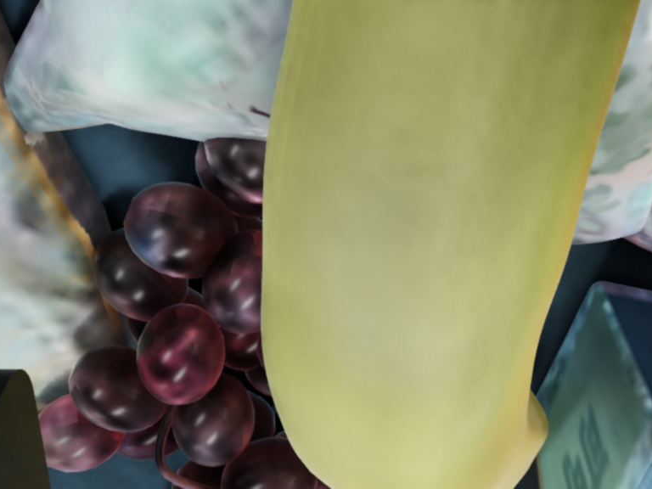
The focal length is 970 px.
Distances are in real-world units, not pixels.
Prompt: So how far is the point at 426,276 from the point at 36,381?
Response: 12.8 centimetres.

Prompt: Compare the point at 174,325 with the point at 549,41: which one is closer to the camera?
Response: The point at 549,41.

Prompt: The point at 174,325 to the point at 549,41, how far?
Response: 10.7 centimetres.

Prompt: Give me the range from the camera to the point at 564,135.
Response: 9.5 centimetres.

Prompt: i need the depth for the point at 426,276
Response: 9.9 centimetres.

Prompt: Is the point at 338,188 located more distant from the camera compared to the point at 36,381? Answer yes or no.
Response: No.

